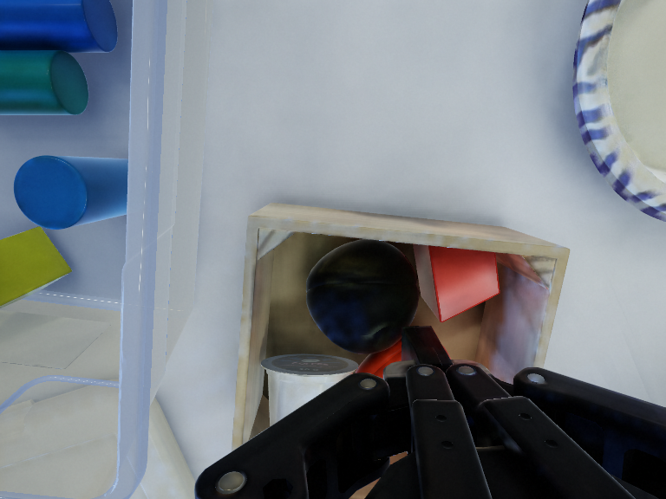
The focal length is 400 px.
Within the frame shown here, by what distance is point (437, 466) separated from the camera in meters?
0.077

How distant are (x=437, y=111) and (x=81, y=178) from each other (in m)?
0.168

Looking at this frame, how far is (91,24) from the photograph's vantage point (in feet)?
0.582

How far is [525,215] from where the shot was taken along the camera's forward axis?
0.729ft

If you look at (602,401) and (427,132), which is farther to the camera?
(427,132)

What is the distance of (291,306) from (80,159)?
124 mm

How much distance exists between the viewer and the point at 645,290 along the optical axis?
0.231 metres

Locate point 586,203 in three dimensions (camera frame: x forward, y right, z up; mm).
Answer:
(221, 139, 25)

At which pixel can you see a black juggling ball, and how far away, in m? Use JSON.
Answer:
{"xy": [346, 306], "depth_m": 0.177}

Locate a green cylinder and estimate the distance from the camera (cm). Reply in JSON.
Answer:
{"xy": [28, 78], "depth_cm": 17.7}

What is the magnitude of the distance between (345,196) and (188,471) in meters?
0.197

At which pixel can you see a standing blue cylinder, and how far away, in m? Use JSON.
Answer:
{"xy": [49, 206], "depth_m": 0.158}

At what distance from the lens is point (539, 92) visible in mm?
209

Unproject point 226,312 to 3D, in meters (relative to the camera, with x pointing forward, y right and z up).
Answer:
(0.233, -0.062, -0.036)

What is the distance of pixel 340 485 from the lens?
109mm

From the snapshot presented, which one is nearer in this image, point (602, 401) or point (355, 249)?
point (602, 401)

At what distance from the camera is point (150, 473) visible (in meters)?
0.240

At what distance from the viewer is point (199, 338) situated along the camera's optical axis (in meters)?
0.236

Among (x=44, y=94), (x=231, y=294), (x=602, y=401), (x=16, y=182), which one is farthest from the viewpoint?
(x=231, y=294)

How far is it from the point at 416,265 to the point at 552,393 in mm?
118
